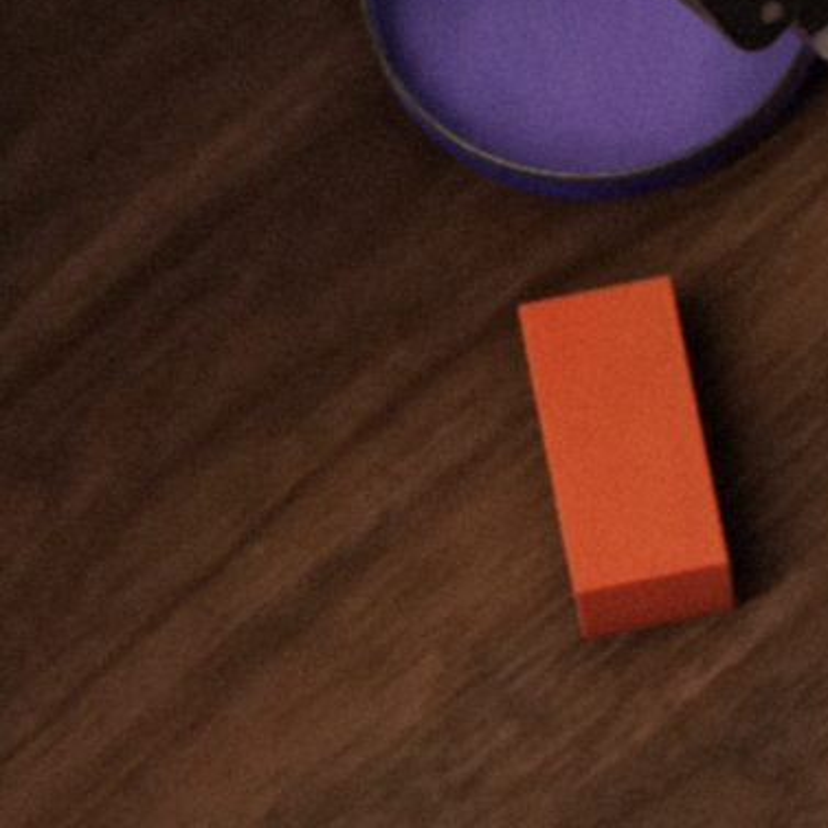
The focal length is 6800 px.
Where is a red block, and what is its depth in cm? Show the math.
Pixel: (640, 552)
Opposite edges: (594, 290), (660, 623)
Size in the image = √((660 − 594)² + (623 − 290)²) = 339 px
Actual size ≈ 6.5 cm
Distance from the camera = focal length × actual size ÷ size in the image = 6800 × 6.5 ÷ 339 = 130.4 cm
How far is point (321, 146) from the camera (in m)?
1.35
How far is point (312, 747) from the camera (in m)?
1.30
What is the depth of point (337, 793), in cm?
130.0
